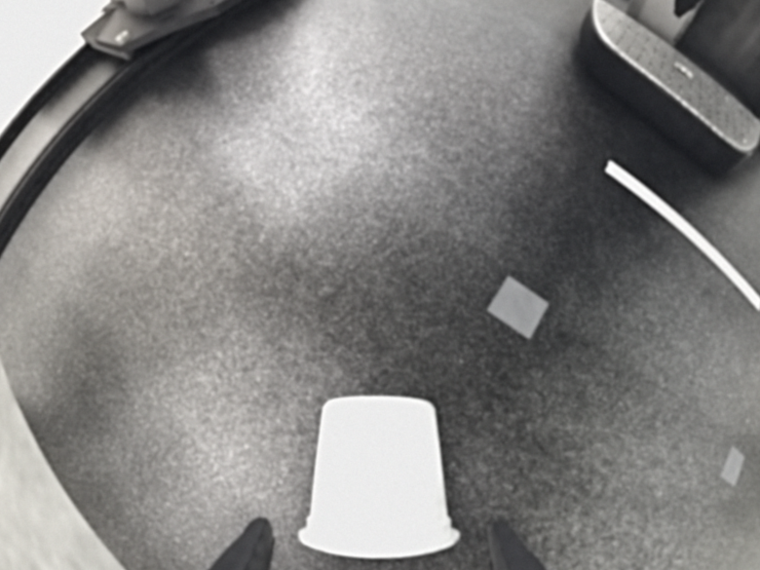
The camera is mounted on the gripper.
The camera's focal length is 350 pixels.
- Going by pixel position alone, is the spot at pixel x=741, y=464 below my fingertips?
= no
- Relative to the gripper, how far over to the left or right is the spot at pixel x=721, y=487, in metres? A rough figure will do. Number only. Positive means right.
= 0.19
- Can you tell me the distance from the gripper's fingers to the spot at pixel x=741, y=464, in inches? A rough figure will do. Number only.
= 8
